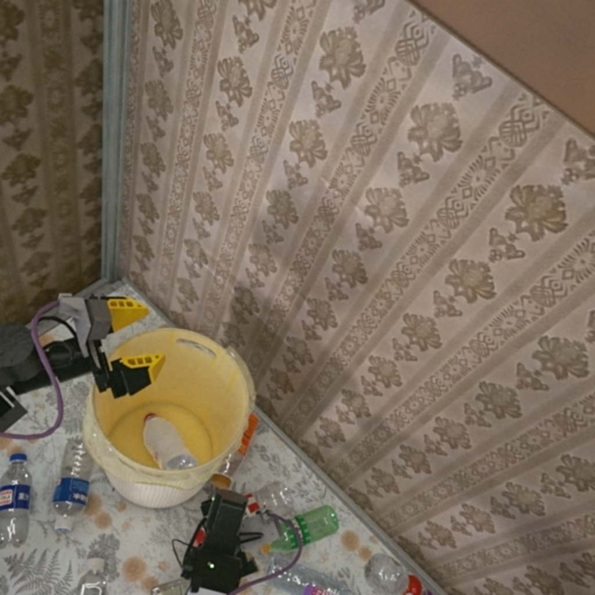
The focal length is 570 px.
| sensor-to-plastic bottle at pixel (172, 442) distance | 104.6 centimetres |
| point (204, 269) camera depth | 113.2 centimetres |
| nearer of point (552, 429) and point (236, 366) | point (552, 429) |
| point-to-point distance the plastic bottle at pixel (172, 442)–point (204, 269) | 33.4 centimetres |
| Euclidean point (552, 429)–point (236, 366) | 50.9 centimetres |
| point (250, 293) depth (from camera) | 106.6 centimetres |
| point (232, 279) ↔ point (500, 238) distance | 55.7 centimetres |
